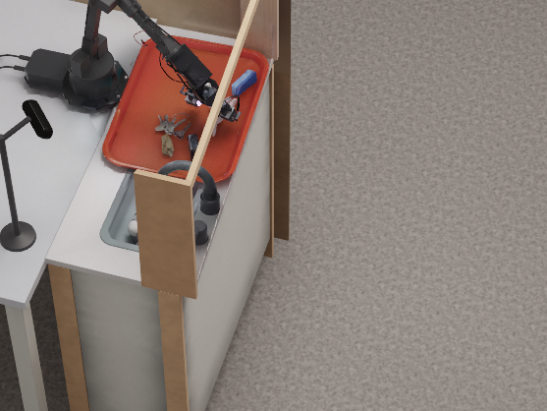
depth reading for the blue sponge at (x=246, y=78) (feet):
14
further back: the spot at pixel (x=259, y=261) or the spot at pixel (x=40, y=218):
spot at pixel (x=259, y=261)
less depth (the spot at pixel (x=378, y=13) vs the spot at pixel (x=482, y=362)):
spot at pixel (x=482, y=362)
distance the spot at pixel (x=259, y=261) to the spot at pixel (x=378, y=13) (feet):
3
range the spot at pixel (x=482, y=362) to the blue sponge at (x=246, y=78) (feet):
3
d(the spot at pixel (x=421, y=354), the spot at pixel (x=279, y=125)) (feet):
2
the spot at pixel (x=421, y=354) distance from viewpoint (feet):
16
